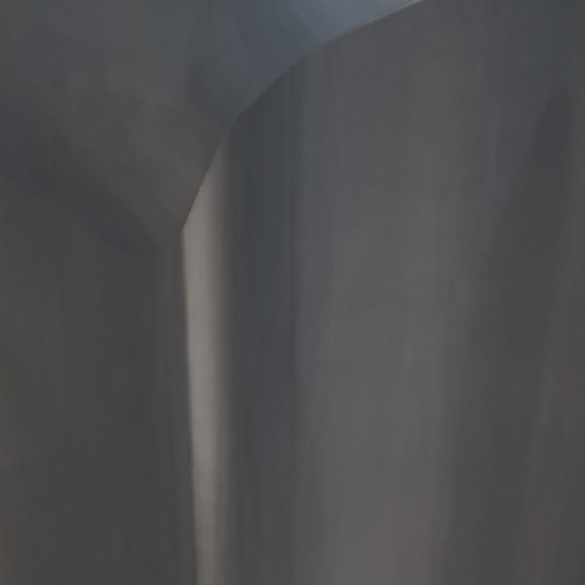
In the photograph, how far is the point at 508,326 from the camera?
0.56 metres

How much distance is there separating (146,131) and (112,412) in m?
0.08

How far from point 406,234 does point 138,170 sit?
0.05 m

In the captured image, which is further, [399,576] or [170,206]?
[399,576]

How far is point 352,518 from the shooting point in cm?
57.6

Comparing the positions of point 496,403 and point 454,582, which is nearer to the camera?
point 496,403

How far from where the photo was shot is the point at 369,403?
0.55 metres

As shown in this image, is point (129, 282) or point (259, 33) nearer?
point (259, 33)

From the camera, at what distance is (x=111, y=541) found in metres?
0.58

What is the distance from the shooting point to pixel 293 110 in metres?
0.48

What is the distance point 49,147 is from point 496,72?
7.2 cm

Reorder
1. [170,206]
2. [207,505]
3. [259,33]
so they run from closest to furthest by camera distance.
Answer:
[259,33], [170,206], [207,505]

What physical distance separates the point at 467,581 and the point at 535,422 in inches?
1.85

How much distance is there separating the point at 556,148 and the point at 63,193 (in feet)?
0.28

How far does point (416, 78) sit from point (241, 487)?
9.2cm

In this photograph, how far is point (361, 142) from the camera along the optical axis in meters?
0.49

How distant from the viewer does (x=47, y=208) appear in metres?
0.50

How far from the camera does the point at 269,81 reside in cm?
47.1

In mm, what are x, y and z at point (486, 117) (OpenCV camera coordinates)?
(31, -28, 514)

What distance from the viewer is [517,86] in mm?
512

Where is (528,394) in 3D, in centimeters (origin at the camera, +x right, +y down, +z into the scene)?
(4.3, 1.8, 58.2)

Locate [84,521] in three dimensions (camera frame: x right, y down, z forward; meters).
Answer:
(-0.037, 0.041, 0.572)

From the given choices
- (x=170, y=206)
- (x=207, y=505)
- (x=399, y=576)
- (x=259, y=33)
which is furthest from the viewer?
(x=399, y=576)
